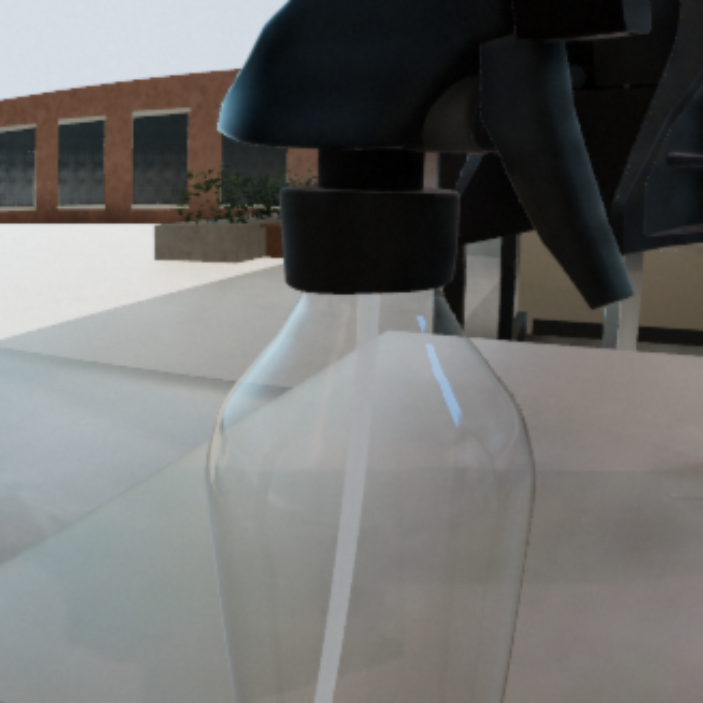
Q: Please verify whether the lens is less than 5 in from the surface at (54, 603). Reply YES or NO.
A: NO
Q: What's the depth to the clear spray bottle at (396, 424) in inches? Round it.
A: 4 in
Q: depth from camera for the surface at (297, 235)
In inches, please. Round it.
A: 4 in
Q: The surface at (568, 108) from the surface at (136, 680), distance in inches? Round it.
A: 8 in
